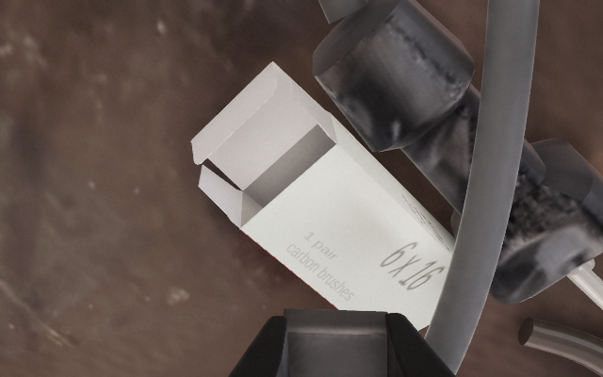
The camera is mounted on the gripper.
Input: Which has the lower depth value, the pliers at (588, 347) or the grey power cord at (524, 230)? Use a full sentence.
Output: Comparing how far the pliers at (588, 347) and the grey power cord at (524, 230) are from the camera, the nearer is the grey power cord.
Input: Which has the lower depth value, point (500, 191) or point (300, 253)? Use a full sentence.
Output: Comparing how far point (500, 191) and point (300, 253) are from the camera, the nearer is point (500, 191).
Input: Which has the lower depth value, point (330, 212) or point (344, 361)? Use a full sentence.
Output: Comparing how far point (330, 212) and point (344, 361) are from the camera, the nearer is point (344, 361).
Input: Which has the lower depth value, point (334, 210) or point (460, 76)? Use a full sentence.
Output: Comparing how far point (334, 210) and point (460, 76) are from the camera, the nearer is point (460, 76).
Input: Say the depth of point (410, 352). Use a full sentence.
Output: The range from the camera to point (410, 352) is 9.3 cm.
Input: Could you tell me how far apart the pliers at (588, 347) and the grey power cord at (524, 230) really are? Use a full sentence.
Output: The pliers at (588, 347) and the grey power cord at (524, 230) are 6.4 cm apart.
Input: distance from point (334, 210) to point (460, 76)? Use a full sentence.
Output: The real-world distance between point (334, 210) and point (460, 76) is approximately 4.0 cm.
